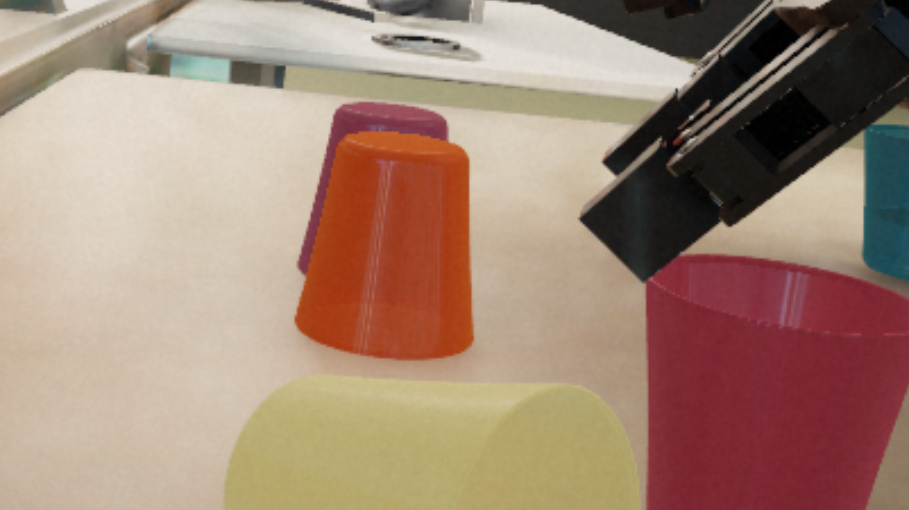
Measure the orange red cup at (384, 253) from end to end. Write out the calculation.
Real size: about 9.5 cm
Endpoints: (384, 132), (384, 358)
Size in the image = 358 - 132 = 226 px
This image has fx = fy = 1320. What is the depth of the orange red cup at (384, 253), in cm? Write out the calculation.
Depth = focal length * real size / size in the image = 1320 * 9.5 / 226 = 55.5 cm
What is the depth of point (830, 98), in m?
0.215
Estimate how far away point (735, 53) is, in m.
0.275
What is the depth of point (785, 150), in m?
0.231
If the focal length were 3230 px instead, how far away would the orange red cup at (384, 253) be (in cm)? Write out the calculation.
Depth = focal length * real size / size in the image = 3230 * 9.5 / 226 = 135.8 cm
